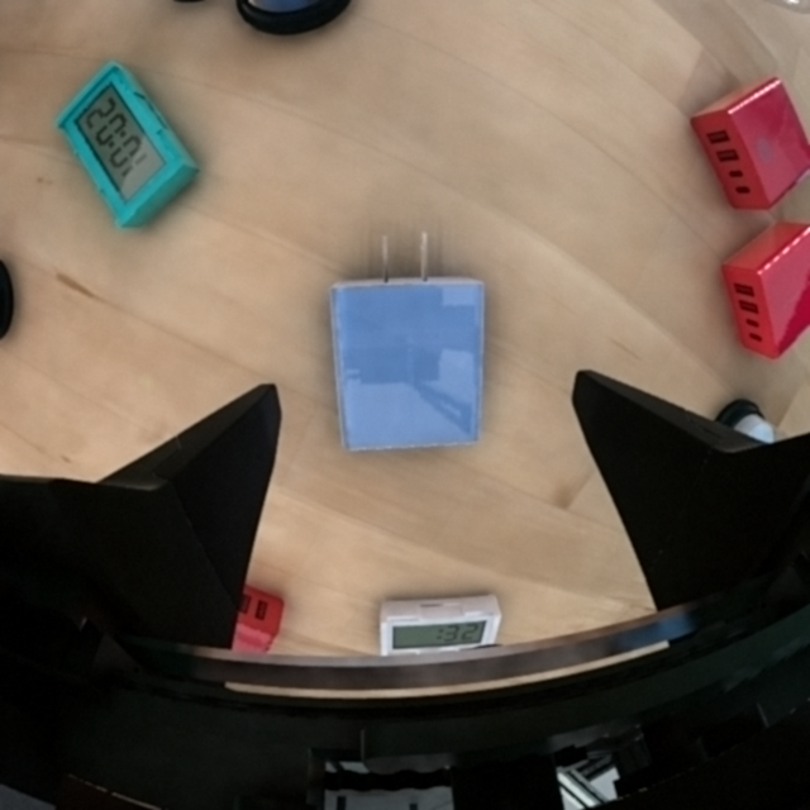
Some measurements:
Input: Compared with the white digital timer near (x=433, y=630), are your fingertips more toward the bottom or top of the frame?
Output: top
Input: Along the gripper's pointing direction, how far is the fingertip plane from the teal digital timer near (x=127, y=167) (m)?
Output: 0.048 m
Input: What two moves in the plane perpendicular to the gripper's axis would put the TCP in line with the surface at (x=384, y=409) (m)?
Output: left by 0.013 m and down by 0.016 m
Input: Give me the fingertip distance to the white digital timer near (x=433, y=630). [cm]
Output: 15.1 cm
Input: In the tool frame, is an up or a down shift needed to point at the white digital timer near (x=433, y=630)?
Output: down
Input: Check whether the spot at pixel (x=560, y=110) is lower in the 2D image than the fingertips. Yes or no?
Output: no
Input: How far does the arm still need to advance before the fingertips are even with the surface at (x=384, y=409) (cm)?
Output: 2.1 cm
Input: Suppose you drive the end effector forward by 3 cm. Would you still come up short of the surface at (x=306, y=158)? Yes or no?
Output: yes
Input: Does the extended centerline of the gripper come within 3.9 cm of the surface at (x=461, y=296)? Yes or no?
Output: yes
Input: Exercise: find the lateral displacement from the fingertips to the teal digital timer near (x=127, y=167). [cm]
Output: left by 10.4 cm
